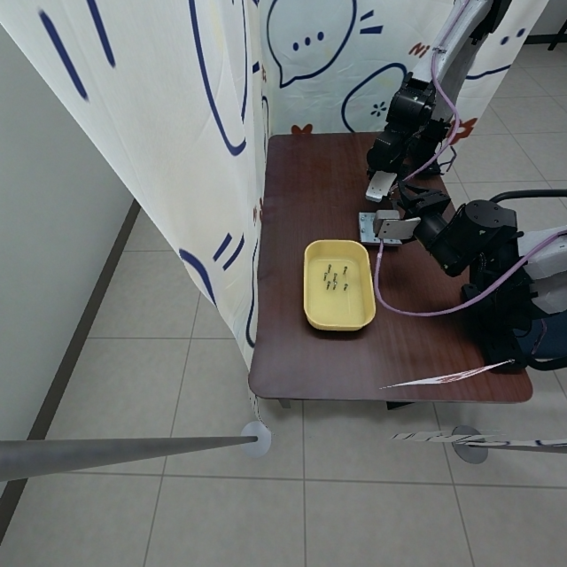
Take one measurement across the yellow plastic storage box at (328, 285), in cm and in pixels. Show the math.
Actual size ≈ 16.1 cm
Opposite edges: (304, 285), (372, 285)
Apparent size = 372 − 304 = 68 px
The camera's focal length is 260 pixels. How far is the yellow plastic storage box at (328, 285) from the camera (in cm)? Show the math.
Depth = focal length × actual size ÷ apparent size = 260 × 16.1 ÷ 68 = 61.6 cm
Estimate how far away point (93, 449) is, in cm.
21.9
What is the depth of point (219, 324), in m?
1.436
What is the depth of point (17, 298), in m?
1.085
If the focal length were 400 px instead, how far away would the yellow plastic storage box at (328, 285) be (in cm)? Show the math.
Depth = focal length × actual size ÷ apparent size = 400 × 16.1 ÷ 68 = 94.7 cm
